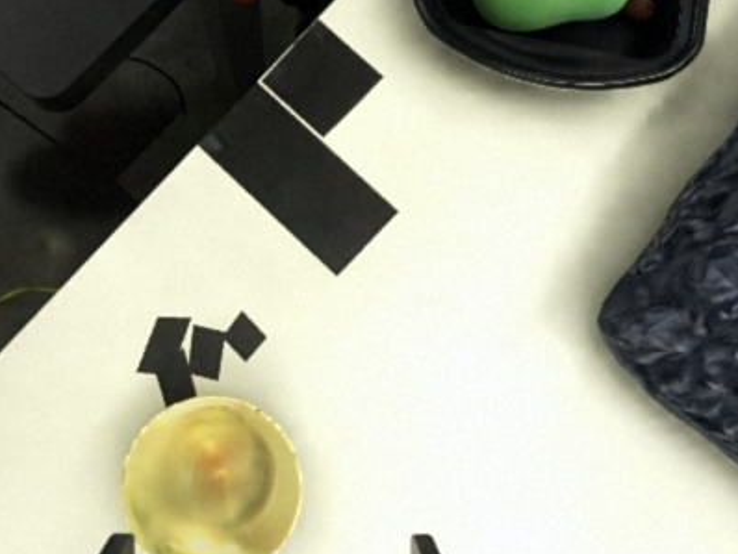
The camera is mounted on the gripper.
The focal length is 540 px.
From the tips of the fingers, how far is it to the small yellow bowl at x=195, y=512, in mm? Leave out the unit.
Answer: 102
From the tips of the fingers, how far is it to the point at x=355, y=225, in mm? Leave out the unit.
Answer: 164
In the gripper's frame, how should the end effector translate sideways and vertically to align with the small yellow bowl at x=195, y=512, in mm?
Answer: 42 to the left, then 39 down
